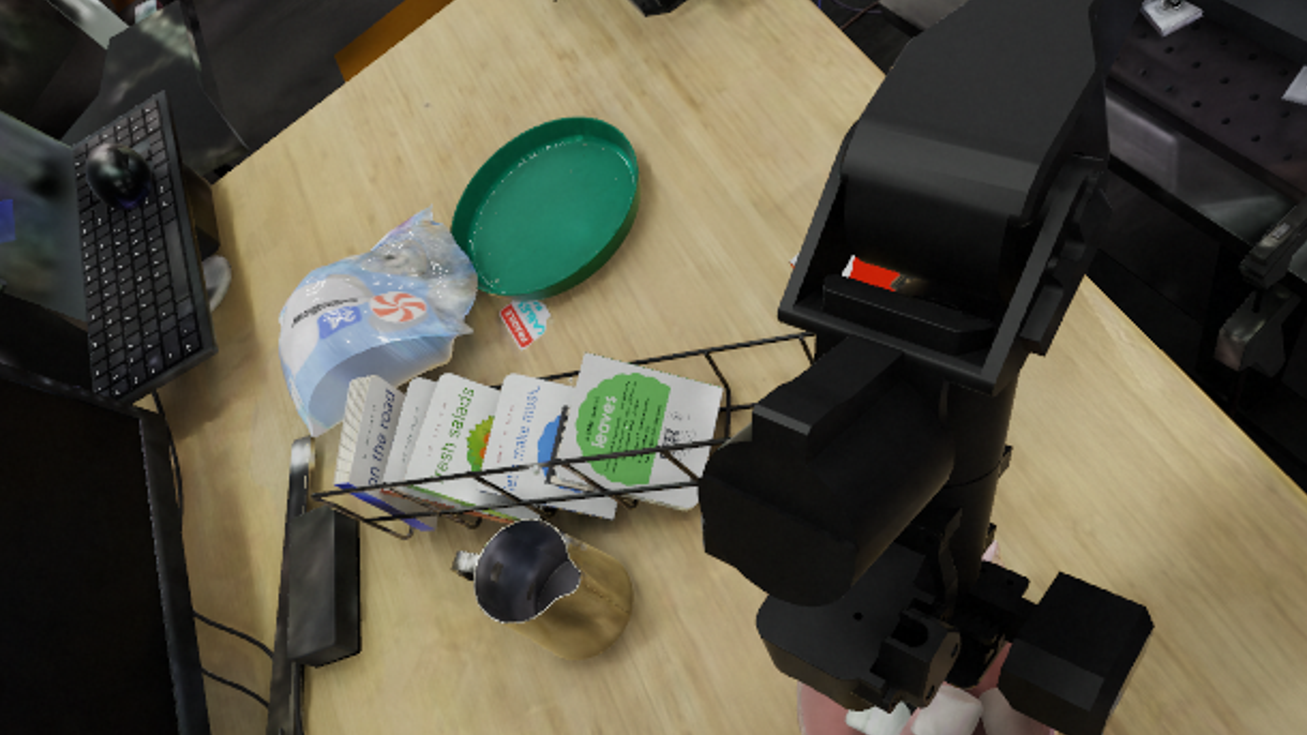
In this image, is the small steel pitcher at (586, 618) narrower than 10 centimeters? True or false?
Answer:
True.
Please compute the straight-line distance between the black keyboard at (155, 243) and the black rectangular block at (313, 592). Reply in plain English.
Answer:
Around 44.9 centimeters, point to point.
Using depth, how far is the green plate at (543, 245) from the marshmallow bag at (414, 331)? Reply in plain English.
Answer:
It's about 14.6 centimeters.
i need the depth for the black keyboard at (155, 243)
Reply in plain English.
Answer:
That's 90.3 centimeters.
